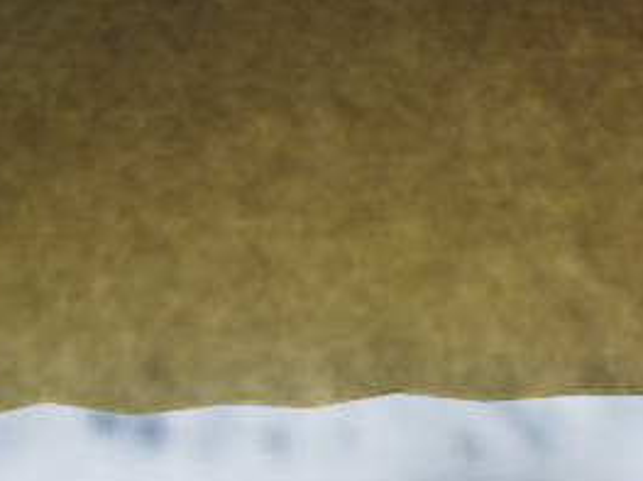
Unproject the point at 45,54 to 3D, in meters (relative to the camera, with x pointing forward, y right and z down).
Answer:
(0.177, -0.075, -0.049)

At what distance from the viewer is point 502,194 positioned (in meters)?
0.172

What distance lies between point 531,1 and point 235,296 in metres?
0.123

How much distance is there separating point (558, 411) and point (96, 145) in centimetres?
13.0

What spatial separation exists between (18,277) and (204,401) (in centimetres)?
5.4

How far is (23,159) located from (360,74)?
9.1 cm

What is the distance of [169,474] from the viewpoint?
5.30 inches

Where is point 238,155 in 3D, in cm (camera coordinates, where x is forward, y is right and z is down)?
(16.9, -2.3, -2.1)

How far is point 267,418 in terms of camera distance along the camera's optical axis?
0.142m

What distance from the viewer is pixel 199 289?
5.99 inches

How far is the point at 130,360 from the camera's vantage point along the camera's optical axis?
14.3 cm

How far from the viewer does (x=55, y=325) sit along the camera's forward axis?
14.5cm

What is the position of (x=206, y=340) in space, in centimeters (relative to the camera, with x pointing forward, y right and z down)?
(14.7, -2.7, 2.4)

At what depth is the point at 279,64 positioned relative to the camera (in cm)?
18.3

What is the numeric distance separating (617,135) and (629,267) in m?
0.038

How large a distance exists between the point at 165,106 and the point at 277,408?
8.5cm

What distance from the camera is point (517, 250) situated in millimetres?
165

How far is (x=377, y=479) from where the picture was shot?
0.139 metres
